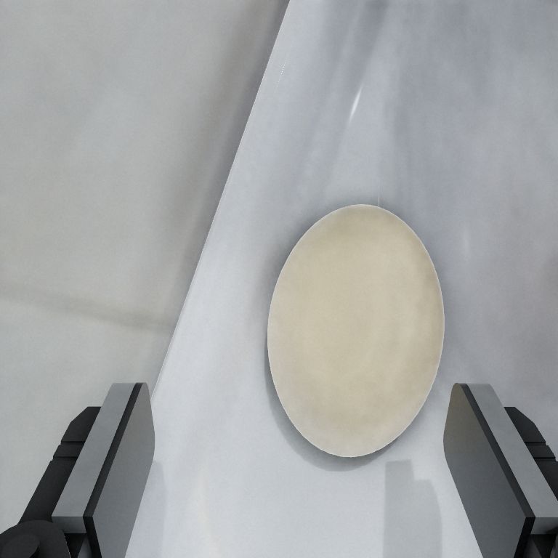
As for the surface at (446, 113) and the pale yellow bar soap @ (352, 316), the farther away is the surface at (446, 113).
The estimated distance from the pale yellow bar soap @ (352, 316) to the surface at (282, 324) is 2.3 centimeters.
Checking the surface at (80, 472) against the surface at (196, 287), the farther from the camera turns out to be the surface at (196, 287).
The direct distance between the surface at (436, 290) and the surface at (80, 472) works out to 10.9 centimeters.
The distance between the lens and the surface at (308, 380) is 15.9 centimeters.
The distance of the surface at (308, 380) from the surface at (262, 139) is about 8.1 centimeters.
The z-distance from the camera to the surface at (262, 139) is 17.9 centimeters.
